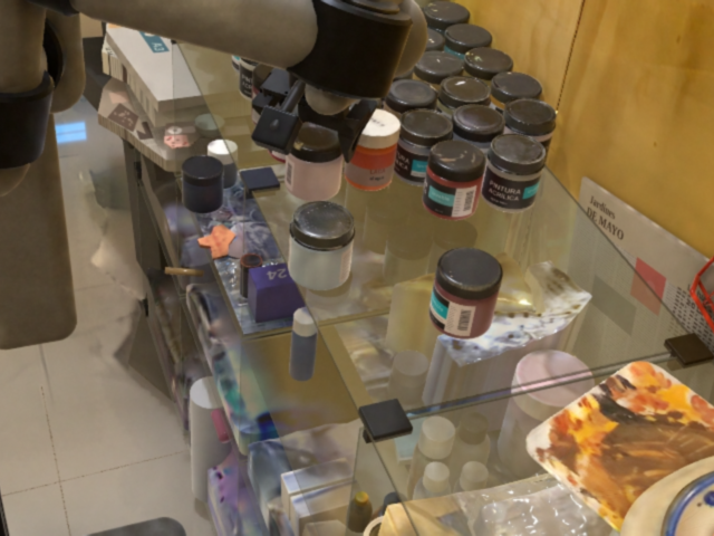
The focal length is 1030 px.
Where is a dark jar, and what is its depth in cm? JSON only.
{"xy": [196, 178], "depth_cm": 160.1}
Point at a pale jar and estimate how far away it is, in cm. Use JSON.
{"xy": [321, 262], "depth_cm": 109.6}
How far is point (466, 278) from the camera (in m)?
1.047
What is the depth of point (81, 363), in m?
2.338
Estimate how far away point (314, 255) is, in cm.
109.0
